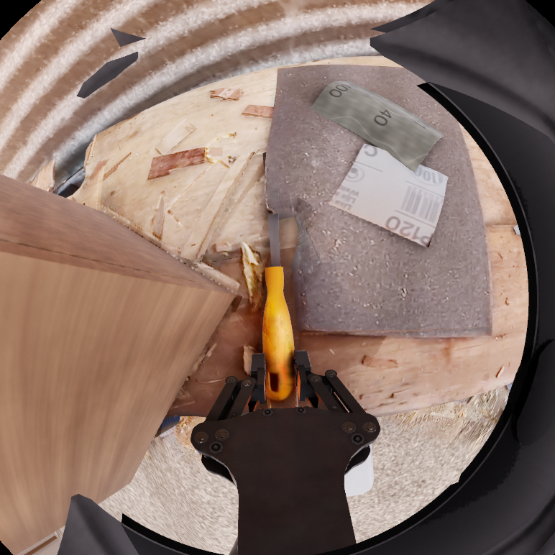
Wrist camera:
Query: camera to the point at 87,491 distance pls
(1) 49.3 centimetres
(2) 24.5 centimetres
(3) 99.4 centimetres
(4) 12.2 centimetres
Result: 4
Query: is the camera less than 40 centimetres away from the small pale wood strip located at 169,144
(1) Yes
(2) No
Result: 1
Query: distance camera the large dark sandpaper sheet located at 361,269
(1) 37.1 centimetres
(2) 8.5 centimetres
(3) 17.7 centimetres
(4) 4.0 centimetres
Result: 3
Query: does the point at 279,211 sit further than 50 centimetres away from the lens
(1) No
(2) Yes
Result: 1
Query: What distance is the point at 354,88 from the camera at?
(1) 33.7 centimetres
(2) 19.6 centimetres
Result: 2
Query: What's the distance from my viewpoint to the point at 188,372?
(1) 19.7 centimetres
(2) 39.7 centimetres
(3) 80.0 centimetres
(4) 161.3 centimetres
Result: 1
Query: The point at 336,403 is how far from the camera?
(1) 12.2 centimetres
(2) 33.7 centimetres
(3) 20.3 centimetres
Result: 1
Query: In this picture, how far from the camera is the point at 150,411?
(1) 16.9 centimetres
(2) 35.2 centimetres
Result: 1
